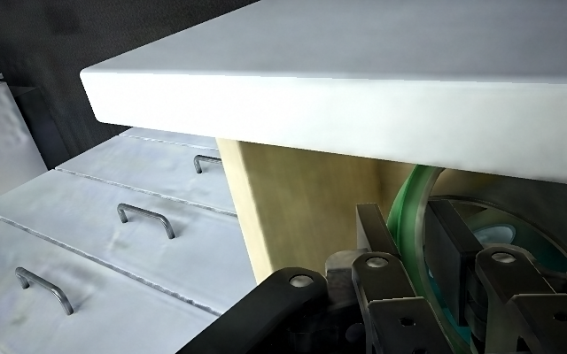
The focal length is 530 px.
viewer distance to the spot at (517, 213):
16.2 centimeters
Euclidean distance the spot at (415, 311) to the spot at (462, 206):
14.7 centimeters
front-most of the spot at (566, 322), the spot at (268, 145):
the spot at (566, 322)
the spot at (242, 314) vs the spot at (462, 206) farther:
the spot at (462, 206)
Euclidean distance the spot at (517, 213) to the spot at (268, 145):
8.5 centimeters
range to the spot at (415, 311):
9.7 centimeters
